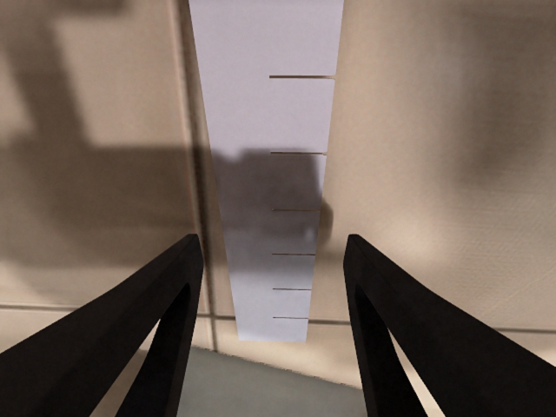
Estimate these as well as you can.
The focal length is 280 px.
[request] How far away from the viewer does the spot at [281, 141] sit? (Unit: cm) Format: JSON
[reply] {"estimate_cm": 8.0}
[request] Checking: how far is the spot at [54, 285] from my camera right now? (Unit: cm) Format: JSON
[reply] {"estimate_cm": 12.1}
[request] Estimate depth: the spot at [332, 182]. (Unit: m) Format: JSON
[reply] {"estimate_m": 0.092}
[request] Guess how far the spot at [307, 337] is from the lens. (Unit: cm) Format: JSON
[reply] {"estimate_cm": 14.6}
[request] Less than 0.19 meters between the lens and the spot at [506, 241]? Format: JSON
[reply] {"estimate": true}
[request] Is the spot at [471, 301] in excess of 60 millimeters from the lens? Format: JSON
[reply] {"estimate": true}
